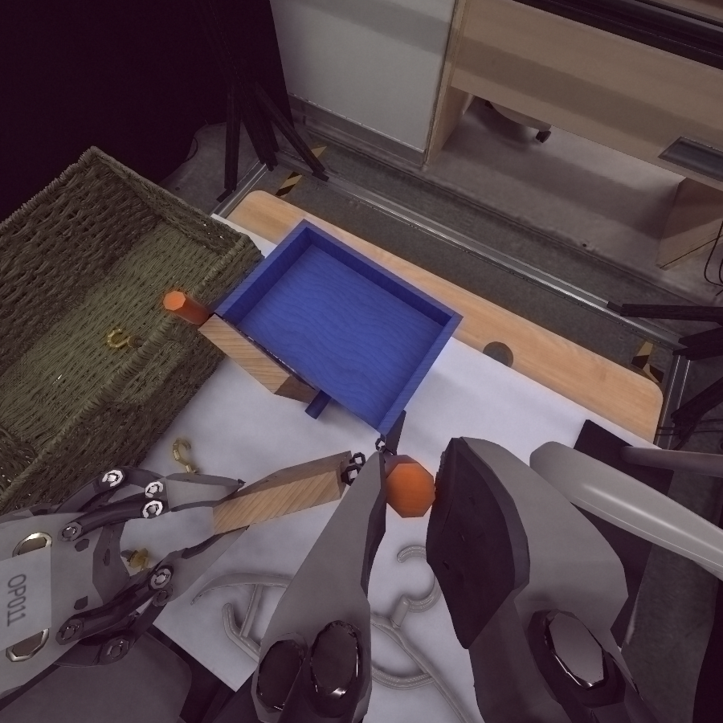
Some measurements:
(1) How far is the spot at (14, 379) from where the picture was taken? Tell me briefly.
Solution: 396 millimeters or so.
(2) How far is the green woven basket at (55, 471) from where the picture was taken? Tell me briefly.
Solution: 272 millimeters or so.
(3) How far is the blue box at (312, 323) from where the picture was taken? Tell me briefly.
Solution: 232 millimeters or so.
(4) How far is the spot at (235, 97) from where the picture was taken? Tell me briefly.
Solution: 983 millimeters or so.
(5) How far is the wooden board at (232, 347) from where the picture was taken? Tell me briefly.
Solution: 207 millimeters or so.
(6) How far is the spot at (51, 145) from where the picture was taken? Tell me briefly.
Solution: 878 millimeters or so.
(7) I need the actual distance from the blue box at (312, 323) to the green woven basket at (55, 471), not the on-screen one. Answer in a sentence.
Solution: The distance is about 291 millimeters.
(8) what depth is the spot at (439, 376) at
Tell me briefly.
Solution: Around 371 millimeters.
